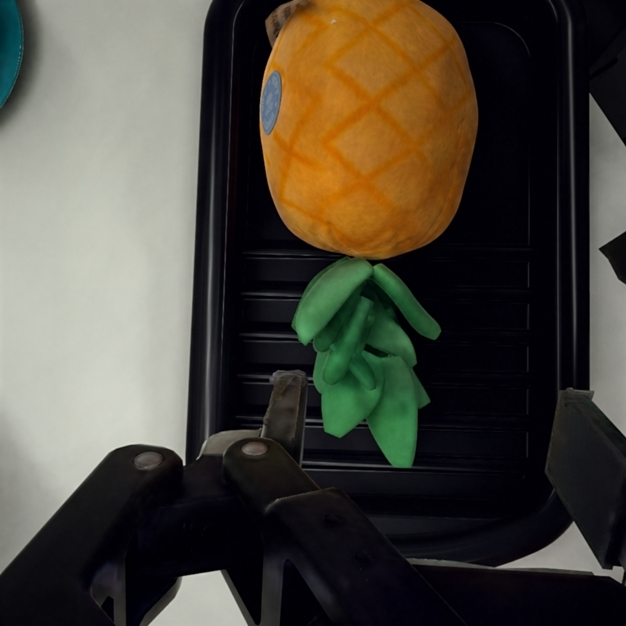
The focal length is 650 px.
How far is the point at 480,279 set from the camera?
0.278 metres

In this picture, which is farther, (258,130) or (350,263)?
(258,130)

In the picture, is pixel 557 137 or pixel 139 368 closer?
pixel 557 137

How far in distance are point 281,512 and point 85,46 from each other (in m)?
0.269

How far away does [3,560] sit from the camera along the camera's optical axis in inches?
10.98

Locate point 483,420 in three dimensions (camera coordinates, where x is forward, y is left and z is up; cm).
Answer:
(27.2, -7.1, -4.5)

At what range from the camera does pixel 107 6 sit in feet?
0.975

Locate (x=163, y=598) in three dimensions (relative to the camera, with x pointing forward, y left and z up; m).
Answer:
(0.114, 0.026, -0.050)

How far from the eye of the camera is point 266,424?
135mm

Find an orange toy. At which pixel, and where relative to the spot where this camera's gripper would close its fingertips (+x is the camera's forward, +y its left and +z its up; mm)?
(384, 153), offset (35, 7, 77)

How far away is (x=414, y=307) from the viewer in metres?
0.236

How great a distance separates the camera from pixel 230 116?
260 millimetres

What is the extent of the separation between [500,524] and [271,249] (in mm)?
143

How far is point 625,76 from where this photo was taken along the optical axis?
1064 millimetres

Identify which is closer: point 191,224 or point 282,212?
point 282,212

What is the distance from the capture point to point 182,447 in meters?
0.280

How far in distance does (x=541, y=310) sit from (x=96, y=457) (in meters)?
0.196

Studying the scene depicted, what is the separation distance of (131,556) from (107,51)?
9.86 inches
